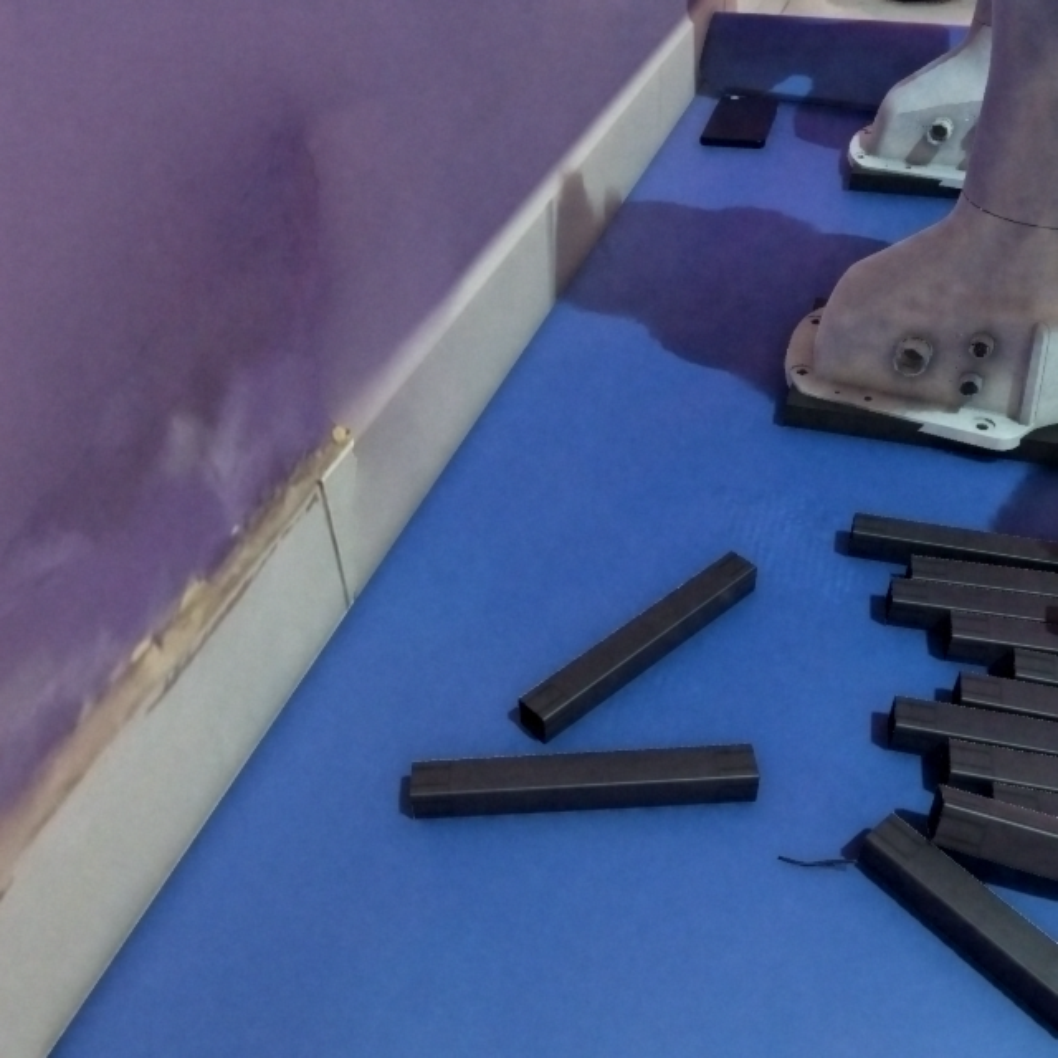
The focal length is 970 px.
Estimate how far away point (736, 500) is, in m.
0.657
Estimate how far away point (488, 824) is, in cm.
47.7
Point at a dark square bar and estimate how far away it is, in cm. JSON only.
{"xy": [918, 736], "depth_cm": 48.4}
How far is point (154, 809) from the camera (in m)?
0.446
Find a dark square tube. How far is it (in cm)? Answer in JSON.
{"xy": [667, 786], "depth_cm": 46.6}
